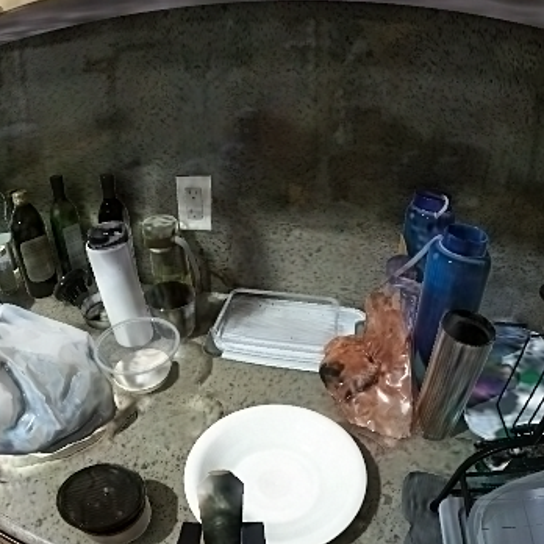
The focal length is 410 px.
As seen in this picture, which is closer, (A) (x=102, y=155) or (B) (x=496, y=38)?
(B) (x=496, y=38)

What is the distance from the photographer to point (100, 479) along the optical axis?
418mm

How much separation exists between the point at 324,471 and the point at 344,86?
1.916 ft

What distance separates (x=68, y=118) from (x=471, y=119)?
30.61 inches

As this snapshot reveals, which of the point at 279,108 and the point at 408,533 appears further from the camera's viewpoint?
the point at 279,108

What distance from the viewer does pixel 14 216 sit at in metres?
0.747

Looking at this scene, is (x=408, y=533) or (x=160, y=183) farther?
(x=160, y=183)

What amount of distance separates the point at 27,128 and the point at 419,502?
101.2cm

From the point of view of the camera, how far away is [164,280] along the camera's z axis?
791 millimetres

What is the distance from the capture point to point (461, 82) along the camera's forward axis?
583 mm

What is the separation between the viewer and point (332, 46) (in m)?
0.597

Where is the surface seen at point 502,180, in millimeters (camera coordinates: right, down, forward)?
(418, -160, 648)

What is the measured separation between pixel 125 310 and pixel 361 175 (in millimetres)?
473

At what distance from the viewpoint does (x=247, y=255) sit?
0.821 m

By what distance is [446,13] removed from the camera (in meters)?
0.532

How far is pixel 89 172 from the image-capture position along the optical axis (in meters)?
0.792

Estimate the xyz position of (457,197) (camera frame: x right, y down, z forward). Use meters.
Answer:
(0.336, -0.131, 0.682)
